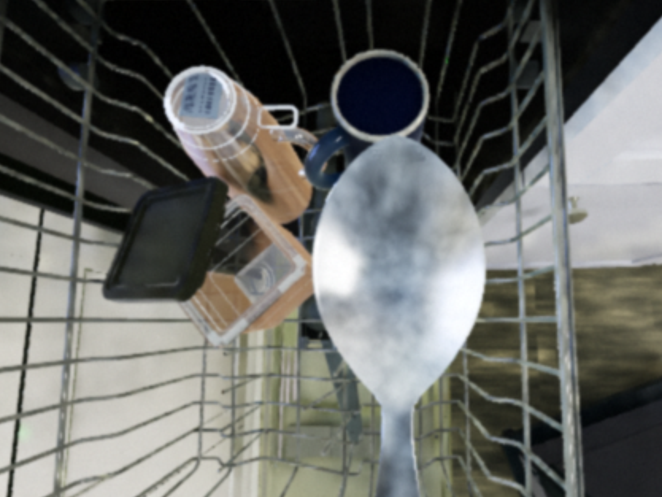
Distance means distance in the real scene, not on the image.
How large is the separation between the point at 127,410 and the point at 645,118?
2.324 ft

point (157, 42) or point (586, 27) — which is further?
point (157, 42)

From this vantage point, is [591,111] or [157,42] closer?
[591,111]

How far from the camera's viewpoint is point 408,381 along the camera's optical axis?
0.065 meters

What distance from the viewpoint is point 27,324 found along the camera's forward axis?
390mm

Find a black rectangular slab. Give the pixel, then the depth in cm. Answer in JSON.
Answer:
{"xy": [183, 219], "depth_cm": 26.5}

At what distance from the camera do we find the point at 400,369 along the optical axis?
6.8cm

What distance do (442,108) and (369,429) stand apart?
2.622 feet

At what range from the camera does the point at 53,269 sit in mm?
424

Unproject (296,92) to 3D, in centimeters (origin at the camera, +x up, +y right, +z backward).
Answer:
(38.5, -5.7, -88.7)

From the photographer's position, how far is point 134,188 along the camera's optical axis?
45.6 centimetres

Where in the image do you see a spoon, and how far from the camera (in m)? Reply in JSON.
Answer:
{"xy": [424, 305], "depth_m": 0.074}

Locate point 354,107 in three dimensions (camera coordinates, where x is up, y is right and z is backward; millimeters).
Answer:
(100, 26, -243)

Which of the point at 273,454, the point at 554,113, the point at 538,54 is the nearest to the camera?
the point at 554,113

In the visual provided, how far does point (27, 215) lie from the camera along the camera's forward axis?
40.9 centimetres

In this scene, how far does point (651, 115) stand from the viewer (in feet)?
0.637

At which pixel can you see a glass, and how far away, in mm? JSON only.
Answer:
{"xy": [205, 110], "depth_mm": 238}

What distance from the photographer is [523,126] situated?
1.027 ft

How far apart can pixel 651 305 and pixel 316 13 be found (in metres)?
1.248

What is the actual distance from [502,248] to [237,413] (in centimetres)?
77.7
